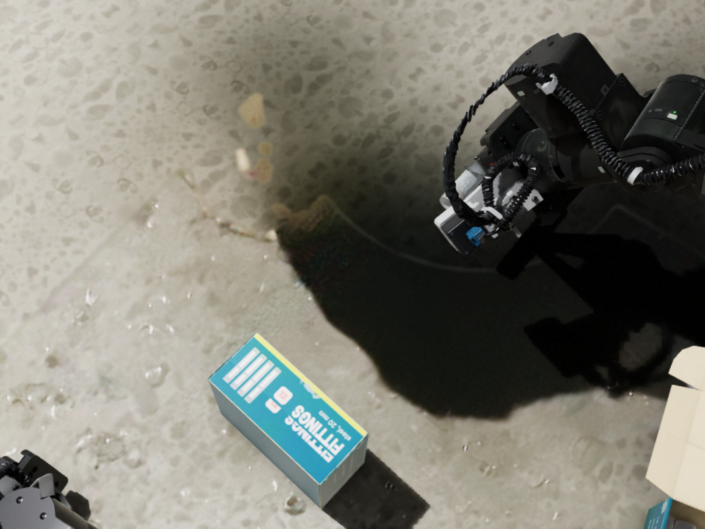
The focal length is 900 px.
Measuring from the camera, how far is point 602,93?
68.1cm

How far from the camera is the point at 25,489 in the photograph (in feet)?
2.274

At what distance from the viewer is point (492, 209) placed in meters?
0.752

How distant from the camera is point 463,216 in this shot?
2.362 feet

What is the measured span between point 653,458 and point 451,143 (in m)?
0.364

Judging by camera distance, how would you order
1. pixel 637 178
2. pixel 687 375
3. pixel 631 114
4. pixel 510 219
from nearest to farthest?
pixel 637 178 < pixel 631 114 < pixel 510 219 < pixel 687 375

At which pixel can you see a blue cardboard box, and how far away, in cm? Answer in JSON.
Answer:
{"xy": [329, 447], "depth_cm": 77.7}

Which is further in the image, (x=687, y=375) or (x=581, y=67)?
(x=687, y=375)

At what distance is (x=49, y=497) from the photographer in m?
0.685

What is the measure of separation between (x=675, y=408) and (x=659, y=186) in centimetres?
27.8

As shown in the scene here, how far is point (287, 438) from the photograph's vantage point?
78.0 cm

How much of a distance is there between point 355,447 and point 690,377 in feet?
1.092

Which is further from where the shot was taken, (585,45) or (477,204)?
(477,204)

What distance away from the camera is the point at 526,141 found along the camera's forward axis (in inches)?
30.98

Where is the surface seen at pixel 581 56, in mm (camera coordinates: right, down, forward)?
(172, -156, 673)

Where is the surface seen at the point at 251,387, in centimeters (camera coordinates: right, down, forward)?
(-8.9, 10.8, 79.9)

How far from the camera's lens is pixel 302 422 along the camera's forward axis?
2.580 ft

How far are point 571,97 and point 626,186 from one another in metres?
0.083
